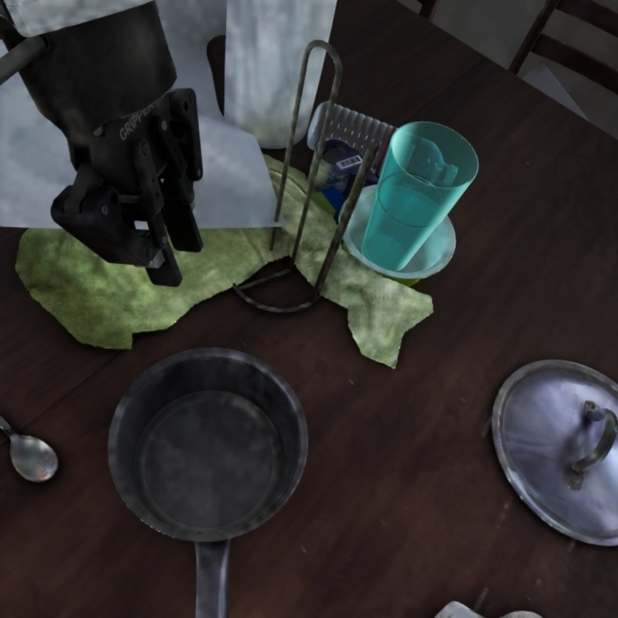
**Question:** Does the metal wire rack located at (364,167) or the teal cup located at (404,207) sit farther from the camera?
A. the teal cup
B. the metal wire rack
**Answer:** A.

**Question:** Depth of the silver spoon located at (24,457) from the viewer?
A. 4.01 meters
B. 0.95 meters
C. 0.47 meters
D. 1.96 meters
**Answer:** C.

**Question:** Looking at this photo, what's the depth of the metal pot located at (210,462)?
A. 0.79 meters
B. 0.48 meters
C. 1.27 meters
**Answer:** B.

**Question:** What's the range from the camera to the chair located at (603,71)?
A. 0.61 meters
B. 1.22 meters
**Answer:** B.

